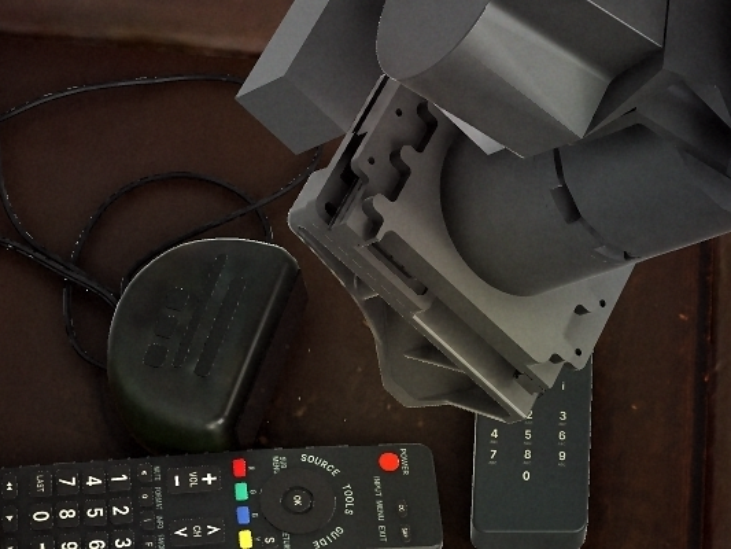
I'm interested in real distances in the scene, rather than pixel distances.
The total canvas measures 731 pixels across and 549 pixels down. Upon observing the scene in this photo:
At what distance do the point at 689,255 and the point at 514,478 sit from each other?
14.3 cm

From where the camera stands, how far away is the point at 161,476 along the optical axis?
1174 millimetres

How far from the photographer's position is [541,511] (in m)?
1.18

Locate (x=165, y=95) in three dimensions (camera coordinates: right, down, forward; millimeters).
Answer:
(-88, -79, 1308)

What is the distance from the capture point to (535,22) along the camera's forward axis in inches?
30.81

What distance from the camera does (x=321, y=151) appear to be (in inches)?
50.75

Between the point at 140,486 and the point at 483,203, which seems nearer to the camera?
the point at 483,203

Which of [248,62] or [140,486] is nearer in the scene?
[140,486]

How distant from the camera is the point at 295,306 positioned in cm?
122.3

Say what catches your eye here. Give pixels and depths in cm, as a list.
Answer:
- black cord [63, 262]: 125.1 cm

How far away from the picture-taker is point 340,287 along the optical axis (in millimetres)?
1254

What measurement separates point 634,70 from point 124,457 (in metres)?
0.47

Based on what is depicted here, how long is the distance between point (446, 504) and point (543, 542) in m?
0.04

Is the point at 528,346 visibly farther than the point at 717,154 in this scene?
Yes

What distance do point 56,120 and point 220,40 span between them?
3.16 inches

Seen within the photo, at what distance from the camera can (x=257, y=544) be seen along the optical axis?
115.9 cm

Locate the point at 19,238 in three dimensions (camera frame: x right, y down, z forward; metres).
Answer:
(-0.147, -0.016, 1.266)

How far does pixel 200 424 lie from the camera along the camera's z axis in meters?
1.17
